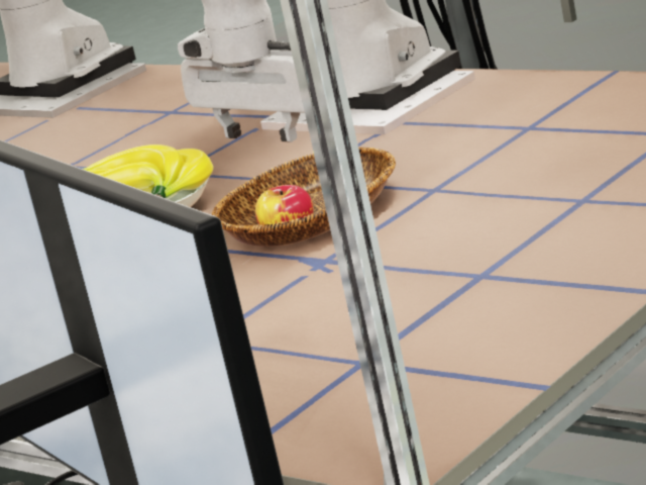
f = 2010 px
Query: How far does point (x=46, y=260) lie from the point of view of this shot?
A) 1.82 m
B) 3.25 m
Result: A
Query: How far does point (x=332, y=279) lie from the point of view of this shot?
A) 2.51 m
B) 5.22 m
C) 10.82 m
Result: A
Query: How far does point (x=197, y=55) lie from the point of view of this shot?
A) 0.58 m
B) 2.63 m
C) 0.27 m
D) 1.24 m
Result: B
